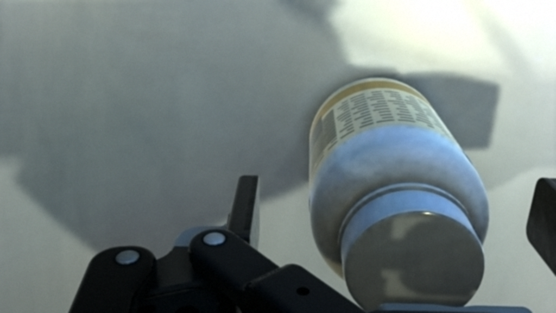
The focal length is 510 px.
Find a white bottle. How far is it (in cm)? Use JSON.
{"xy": [368, 138], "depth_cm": 15.1}
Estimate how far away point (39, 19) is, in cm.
21.3
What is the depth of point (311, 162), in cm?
18.3
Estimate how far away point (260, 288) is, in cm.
9.4
